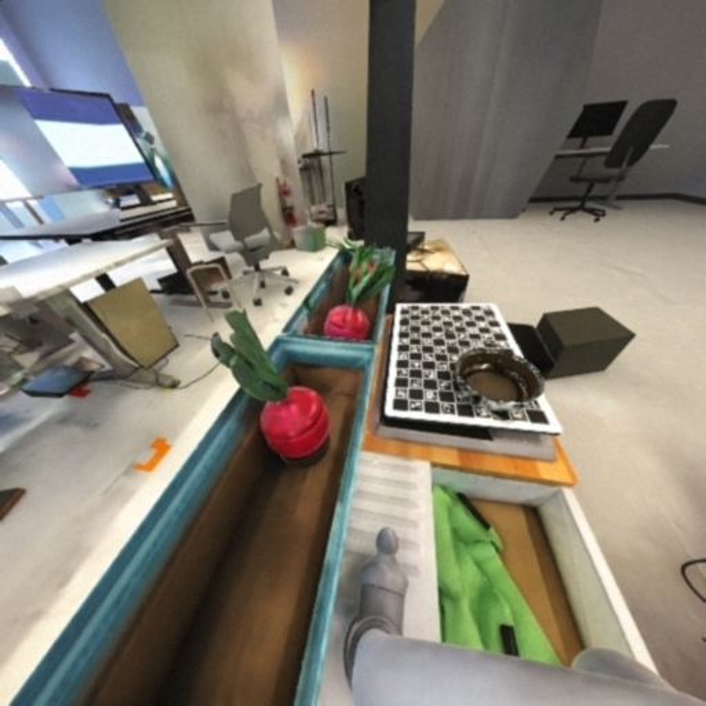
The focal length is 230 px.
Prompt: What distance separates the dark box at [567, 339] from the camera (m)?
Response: Approx. 0.990m.

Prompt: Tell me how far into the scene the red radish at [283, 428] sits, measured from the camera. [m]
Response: Approx. 0.159m.

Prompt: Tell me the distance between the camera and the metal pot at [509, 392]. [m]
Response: Approx. 0.309m.

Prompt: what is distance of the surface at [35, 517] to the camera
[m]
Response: Approx. 0.789m.

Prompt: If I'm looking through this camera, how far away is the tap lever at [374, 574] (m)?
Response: Approx. 0.173m.

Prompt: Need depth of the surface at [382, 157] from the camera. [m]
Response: Approx. 0.379m.

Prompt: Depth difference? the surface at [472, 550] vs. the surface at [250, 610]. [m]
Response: Approx. 0.145m.

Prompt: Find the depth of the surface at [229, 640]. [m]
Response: Approx. 0.123m.

